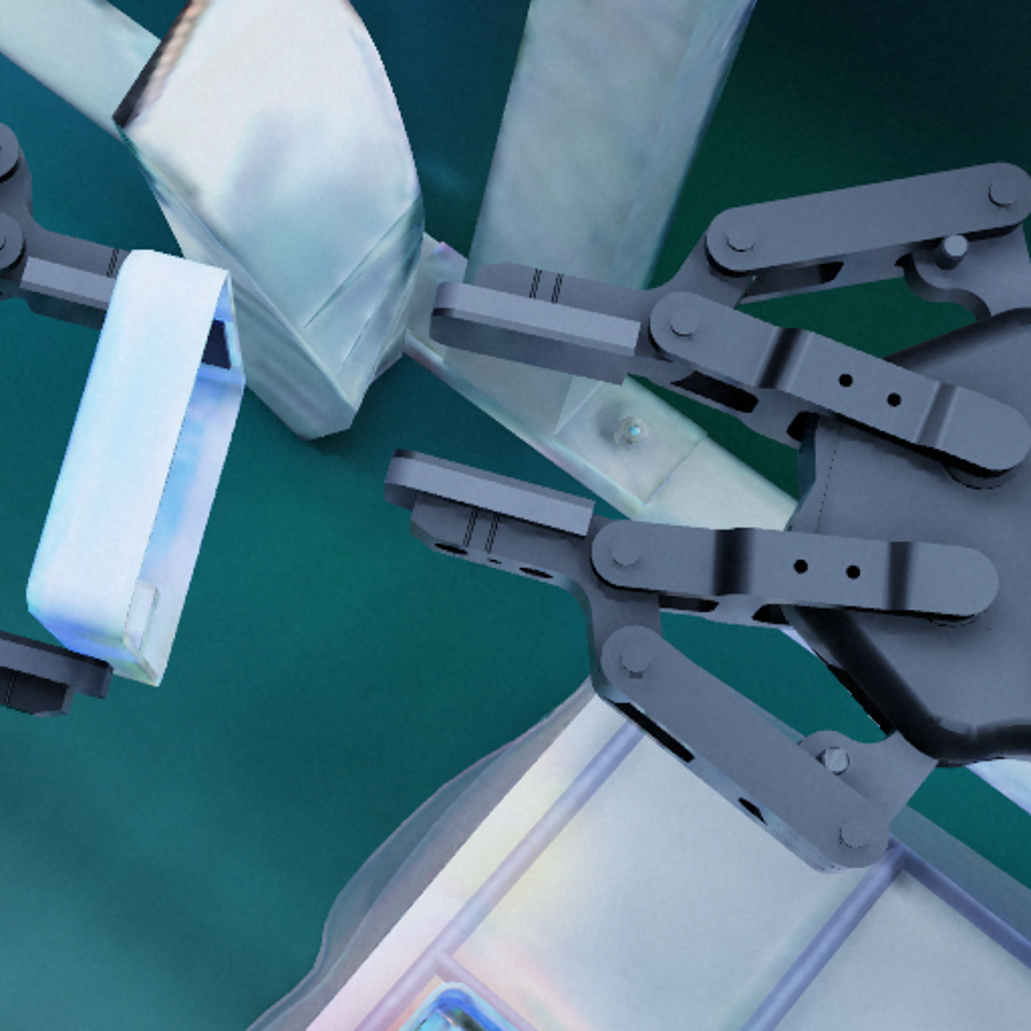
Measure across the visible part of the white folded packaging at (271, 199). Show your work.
Physical span ≈ 8.6 cm
Endpoints: (179, 247), (404, 133)
Span in the image = √((404 - 179)² + (247 - 133)²) = 252 px
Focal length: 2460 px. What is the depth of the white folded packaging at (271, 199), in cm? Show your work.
Distance = focal length × physical span / span in the image = 2460 × 8.6 / 252 = 84.0 cm
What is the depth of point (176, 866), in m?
0.77
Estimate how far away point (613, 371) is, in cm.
45.9
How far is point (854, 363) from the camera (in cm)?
43.6
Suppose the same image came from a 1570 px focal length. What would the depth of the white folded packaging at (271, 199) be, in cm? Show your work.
Distance = focal length × physical span / span in the image = 1570 × 8.6 / 252 = 53.6 cm
